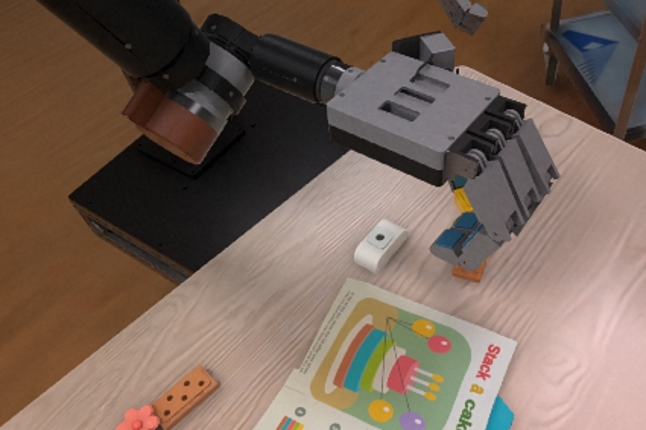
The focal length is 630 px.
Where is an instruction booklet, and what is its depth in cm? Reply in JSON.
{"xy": [376, 423], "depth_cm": 59.1}
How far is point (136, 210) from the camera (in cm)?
129.6
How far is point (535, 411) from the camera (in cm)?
58.9
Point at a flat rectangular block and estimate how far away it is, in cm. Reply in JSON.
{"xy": [196, 386], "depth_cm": 62.2}
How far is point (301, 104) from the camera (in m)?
1.463
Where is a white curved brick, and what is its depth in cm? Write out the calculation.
Location: (380, 248)
Edge pixels: (362, 265), (396, 225)
Span in pixels = sqrt((396 - 362)^2 + (265 - 225)^2) = 52 px
Physical span ≈ 6.2 cm
Depth = focal length * physical span / span in pixels = 630 * 6.2 / 52 = 75.1 cm
